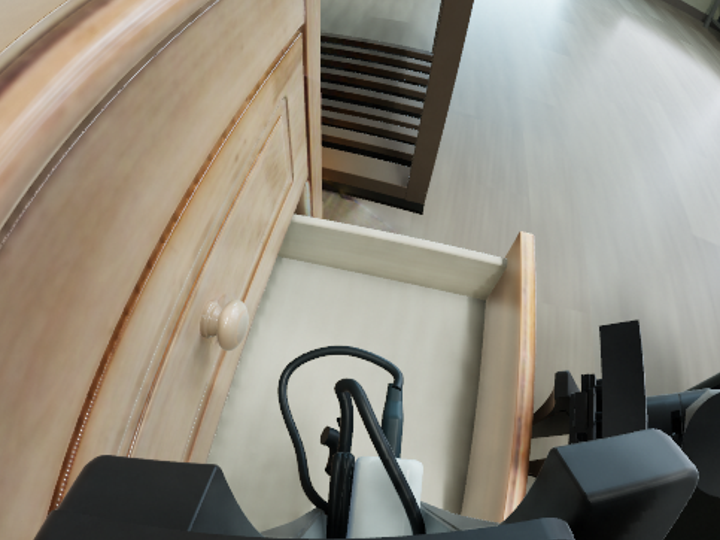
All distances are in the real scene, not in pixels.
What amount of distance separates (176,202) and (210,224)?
0.128 ft

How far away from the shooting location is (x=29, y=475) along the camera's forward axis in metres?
0.09

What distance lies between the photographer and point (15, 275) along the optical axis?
0.08 metres

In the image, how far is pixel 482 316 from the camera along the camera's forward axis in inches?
17.97

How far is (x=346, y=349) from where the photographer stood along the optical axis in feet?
0.54

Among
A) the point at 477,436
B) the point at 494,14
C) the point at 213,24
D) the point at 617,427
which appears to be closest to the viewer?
the point at 213,24

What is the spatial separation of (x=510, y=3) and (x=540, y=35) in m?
0.29

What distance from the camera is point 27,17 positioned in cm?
7.0

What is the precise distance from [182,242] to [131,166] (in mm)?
54

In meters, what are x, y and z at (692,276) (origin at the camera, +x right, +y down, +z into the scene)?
(0.714, 0.000, 0.712)

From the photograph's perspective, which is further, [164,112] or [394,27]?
[394,27]

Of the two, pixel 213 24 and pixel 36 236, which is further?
pixel 213 24

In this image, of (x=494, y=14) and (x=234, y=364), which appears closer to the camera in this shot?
(x=234, y=364)

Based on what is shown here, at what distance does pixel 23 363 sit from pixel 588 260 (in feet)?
2.65

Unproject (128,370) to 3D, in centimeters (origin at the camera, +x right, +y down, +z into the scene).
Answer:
(-9.1, 3.8, 14.5)

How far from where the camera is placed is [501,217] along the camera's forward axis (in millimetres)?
745

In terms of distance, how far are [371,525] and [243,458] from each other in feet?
0.93

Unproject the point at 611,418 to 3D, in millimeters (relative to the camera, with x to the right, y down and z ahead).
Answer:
(135, 76, 187)

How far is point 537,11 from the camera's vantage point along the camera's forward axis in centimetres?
140.7

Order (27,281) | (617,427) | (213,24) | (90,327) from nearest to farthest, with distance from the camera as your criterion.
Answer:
(27,281), (90,327), (213,24), (617,427)

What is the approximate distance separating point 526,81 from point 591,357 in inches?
31.61

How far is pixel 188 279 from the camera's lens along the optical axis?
7.54 inches

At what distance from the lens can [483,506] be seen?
29.2 centimetres
